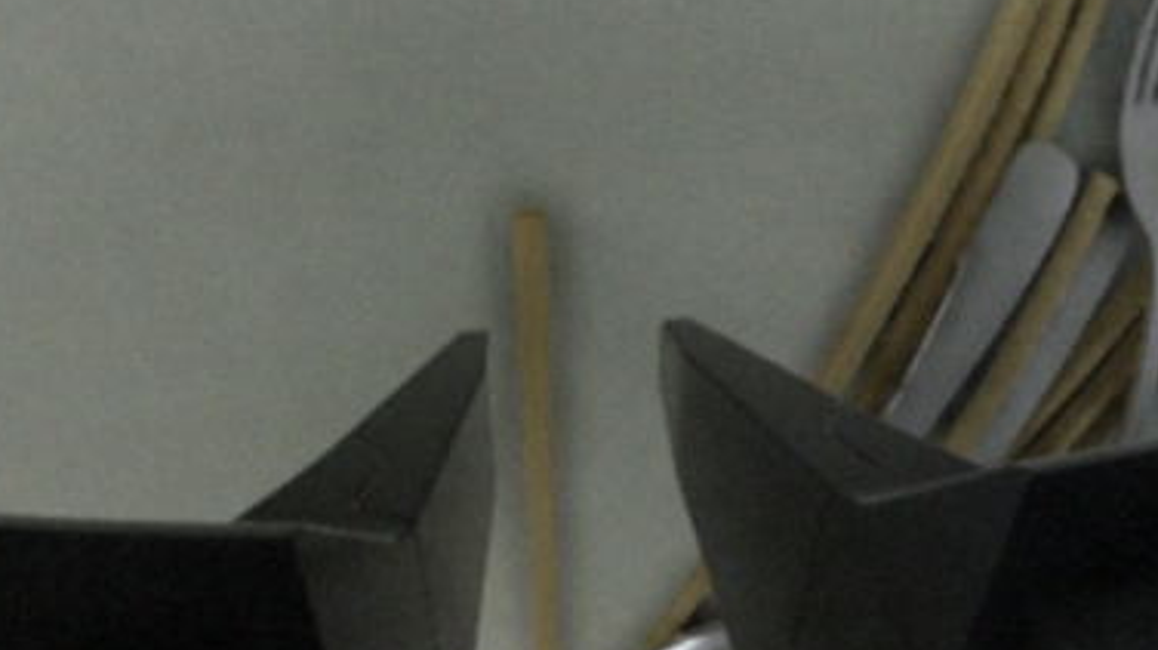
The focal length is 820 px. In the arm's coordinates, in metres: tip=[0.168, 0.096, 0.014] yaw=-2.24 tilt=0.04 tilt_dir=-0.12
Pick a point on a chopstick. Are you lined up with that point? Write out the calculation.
Chopstick: at (531, 241)
Where the gripper would land: (562, 264)
Error right in the image ≈ -0.006 m
Error up in the image ≈ 0.007 m
Image right, in the arm's axes = (cos(yaw), sin(yaw)) = (cos(-2.24), sin(-2.24)) = (-0.620, -0.784)
Image up, in the arm's axes = (-sin(yaw), cos(yaw)) = (0.784, -0.620)
Move = error right · image right + error up · image up = -0.006 · (-0.620, -0.784) + 0.007 · (0.784, -0.620) = (0.009, 0.000) m
New position = tip + move = (0.168, 0.096) + (0.009, 0.000) = (0.177, 0.096) m
Length of the move = √(0.009² + 0.000²) = 0.009 m
Lined up (within 0.02 m)? 0.009 < 0.02, so yes
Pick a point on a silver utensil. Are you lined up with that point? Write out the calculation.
Silver utensil: at (971, 294)
Where the gripper would land: (562, 264)
Error right in the image ≈ 0.076 m
Error up in the image ≈ -0.005 m
Image right, in the arm's axes = (cos(yaw), sin(yaw)) = (cos(-2.24), sin(-2.24)) = (-0.620, -0.784)
Image up, in the arm's axes = (-sin(yaw), cos(yaw)) = (0.784, -0.620)
Move = error right · image right + error up · image up = 0.076 · (-0.620, -0.784) + (-0.005) · (0.784, -0.620) = (-0.051, -0.056) m
New position = tip + move = (0.168, 0.096) + (-0.051, -0.056) = (0.117, 0.040) m
Length of the move = √((-0.051)² + (-0.056)²) = 0.076 m
Lined up (within 0.02 m)? 0.076 ≥ 0.02, so no
